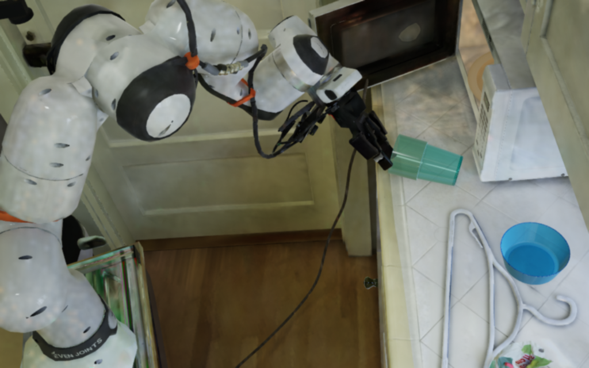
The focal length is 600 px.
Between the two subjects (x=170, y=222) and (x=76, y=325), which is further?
(x=170, y=222)

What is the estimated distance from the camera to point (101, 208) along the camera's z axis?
2.168 m

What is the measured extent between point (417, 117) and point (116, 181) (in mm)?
1204

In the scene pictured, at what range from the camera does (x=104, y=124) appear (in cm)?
197.4

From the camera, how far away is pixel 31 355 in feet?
3.495

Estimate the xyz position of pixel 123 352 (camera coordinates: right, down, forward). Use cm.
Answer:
(-31.4, 30.8, 109.8)

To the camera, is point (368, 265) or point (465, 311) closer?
point (465, 311)

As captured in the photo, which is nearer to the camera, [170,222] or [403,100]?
[403,100]

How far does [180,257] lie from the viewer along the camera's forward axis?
2359mm

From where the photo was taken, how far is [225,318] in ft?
7.051

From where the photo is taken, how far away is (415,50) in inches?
57.13

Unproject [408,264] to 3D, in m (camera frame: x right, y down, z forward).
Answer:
(0.219, 0.155, 1.148)

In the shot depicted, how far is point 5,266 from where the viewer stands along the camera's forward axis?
2.672 ft

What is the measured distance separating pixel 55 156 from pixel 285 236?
165.4cm

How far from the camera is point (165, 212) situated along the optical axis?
2.297m

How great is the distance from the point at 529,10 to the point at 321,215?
4.631ft

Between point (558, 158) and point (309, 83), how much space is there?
1.701 ft
